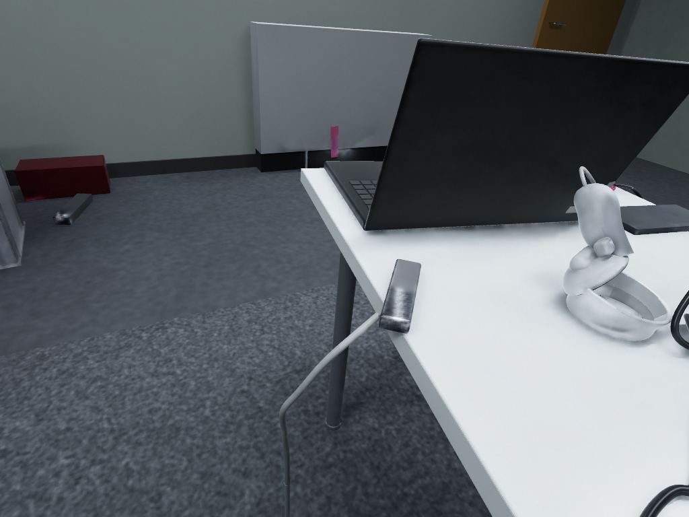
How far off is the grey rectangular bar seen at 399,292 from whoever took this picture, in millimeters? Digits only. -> 405
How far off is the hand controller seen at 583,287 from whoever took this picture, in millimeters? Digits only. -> 399
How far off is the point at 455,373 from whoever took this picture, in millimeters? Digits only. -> 340
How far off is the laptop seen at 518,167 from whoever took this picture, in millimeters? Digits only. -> 510
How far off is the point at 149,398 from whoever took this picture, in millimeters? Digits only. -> 1166
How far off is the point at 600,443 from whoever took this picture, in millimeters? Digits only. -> 294
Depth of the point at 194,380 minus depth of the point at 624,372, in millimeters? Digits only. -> 872
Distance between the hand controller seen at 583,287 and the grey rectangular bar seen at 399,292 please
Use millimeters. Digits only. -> 179
